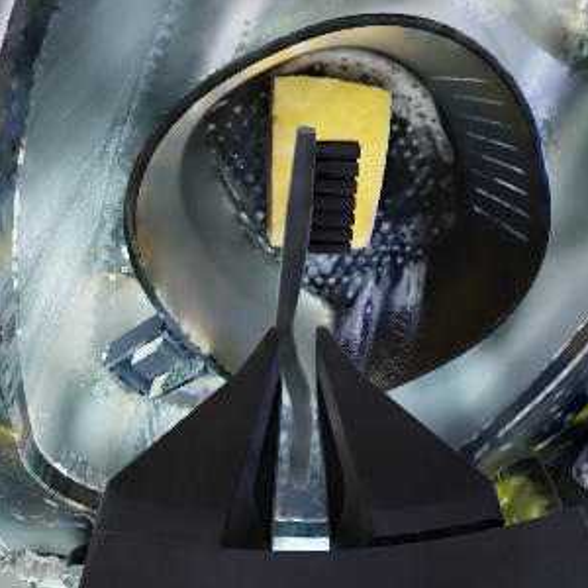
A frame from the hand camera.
Is the spot at x=163, y=265 or the black cleaning brush seen at x=316, y=195 the nearer one?
The black cleaning brush seen at x=316, y=195 is closest.

Does the spot at x=144, y=48 fall at a range of less than 10 cm from the camera?
No

What's the depth of the grey cloth seen at x=24, y=567 in this frame, in cm?
30.0 cm, roughly.

Between the spot at x=373, y=391 and the spot at x=218, y=383, what's closest to the camera?
Looks like the spot at x=373, y=391.

ok so the spot at x=173, y=42 and the spot at x=224, y=200, which one is further away from the camera in this shot
The spot at x=224, y=200.

Is the spot at x=569, y=18 at less than 40 cm from the camera?
Yes

distance the black cleaning brush seen at x=316, y=195 and the grey cloth seen at x=24, y=567
In cm, please.
Just about 57.6 cm.

